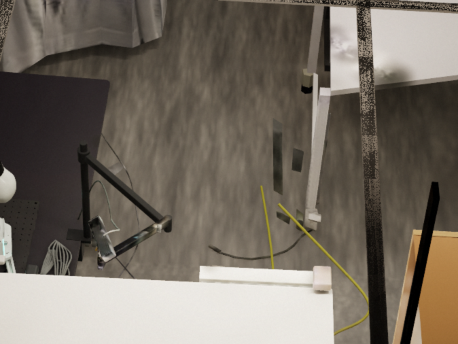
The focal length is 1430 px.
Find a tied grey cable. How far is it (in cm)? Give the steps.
Position in the image: (49, 254)
Opposite edges: (45, 257), (71, 260)
Size in pixels = √((71 − 45)² + (260 − 257)²) = 26 px
Real size ≈ 8.7 cm
Distance from the camera = focal length × real size ÷ size in pixels = 1430 × 8.7 ÷ 26 = 478.5 cm
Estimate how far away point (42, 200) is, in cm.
491.5
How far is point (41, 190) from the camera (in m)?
4.95
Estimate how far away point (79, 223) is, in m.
4.84
